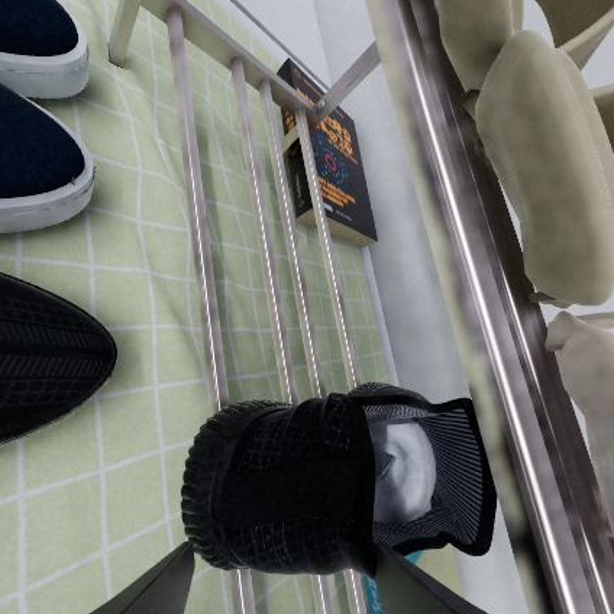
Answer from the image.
Query: What lateral offset separates the black sneaker at x=375, y=445 from the gripper's fingertips?
Result: 6.2 cm right.
Query: The gripper should point straight at the beige slipper at x=569, y=132. How far must it move in each in-plane direction?
Result: 6.6 cm right and 12.4 cm up.
Query: Distance and direction, both horizontal and vertical, from the gripper's aim to the spot at x=49, y=73?
Result: 15.6 cm left and 20.4 cm up.
Query: Report the horizontal and vertical correction that brings the gripper in line with the spot at x=23, y=352.
Result: 12.1 cm left and 4.8 cm up.
Query: The gripper must shift which way to line up with the spot at x=423, y=383, left or right?
Result: Right.
